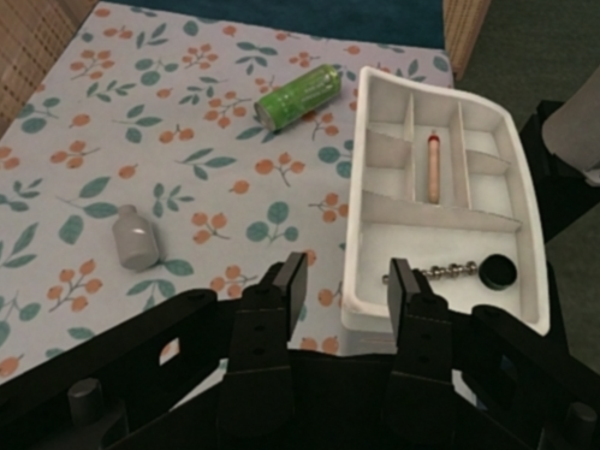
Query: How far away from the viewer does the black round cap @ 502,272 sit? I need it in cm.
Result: ~26.4 cm
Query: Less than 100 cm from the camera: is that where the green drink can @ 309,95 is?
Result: yes
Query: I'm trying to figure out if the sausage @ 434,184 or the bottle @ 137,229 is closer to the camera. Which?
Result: the sausage
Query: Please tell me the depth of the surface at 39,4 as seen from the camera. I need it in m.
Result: ~0.944 m
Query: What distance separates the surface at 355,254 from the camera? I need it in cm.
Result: ~22.9 cm
